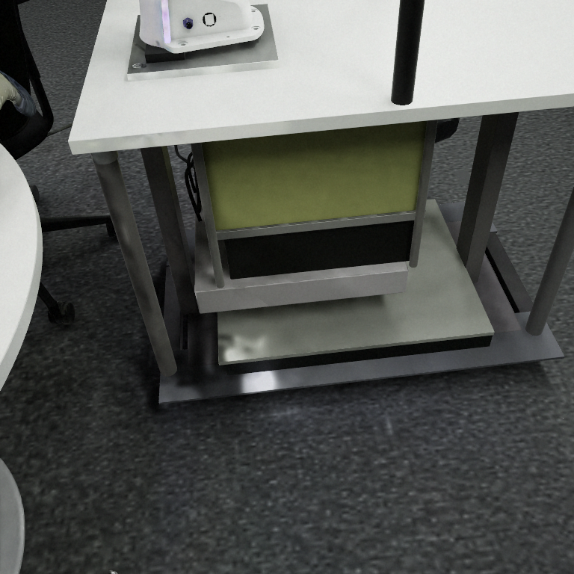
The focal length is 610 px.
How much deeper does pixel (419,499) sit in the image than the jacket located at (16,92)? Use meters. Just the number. 0.24
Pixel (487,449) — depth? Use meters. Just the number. 1.37
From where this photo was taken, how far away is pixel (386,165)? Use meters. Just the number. 1.16
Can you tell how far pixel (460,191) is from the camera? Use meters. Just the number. 2.04
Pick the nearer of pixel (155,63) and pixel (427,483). pixel (155,63)
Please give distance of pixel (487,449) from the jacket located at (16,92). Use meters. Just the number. 1.19
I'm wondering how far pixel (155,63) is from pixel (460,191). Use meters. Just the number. 1.27
